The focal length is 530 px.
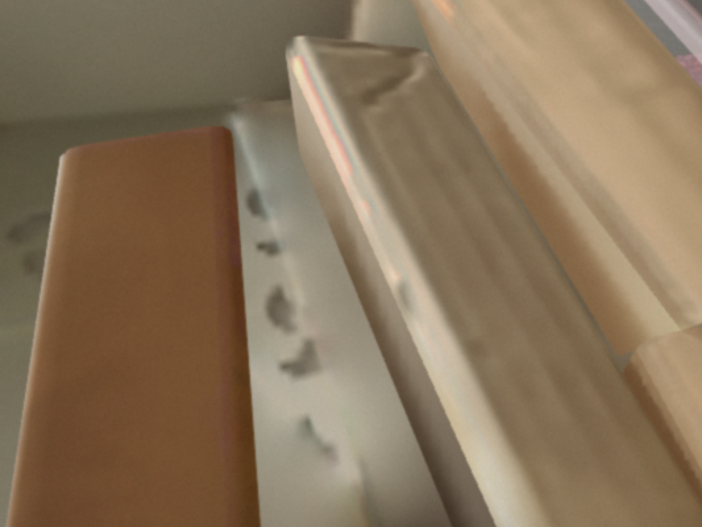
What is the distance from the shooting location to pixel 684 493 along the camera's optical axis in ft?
0.227

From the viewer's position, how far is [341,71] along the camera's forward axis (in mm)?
120

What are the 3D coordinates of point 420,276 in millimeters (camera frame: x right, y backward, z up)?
(12, -88, -2)

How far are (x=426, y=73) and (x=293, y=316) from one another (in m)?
0.063

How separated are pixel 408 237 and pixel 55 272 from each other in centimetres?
6.0

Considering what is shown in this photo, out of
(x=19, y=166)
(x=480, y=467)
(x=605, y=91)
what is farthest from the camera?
(x=19, y=166)

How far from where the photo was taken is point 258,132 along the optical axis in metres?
0.166

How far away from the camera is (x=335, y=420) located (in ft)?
0.370

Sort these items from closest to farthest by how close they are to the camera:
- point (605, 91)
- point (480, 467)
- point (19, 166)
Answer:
1. point (480, 467)
2. point (605, 91)
3. point (19, 166)

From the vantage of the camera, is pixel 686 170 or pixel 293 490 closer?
pixel 686 170

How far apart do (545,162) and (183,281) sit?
0.071m

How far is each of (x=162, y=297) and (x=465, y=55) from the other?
0.084m

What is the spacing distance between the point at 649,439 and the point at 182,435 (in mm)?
69

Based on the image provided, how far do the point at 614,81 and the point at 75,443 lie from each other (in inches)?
4.17

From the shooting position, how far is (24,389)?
11.6cm

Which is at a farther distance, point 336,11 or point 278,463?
point 336,11

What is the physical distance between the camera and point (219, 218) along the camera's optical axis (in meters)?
0.102

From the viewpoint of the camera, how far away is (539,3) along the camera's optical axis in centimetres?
11.0

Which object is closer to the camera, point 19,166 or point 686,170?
point 686,170

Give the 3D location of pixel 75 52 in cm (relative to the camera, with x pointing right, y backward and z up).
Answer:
(-7.0, -15.2, 5.4)

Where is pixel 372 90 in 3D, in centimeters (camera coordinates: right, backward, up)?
(0.5, -11.7, 3.6)

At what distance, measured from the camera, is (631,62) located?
0.314ft

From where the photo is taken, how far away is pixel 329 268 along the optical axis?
0.450 feet
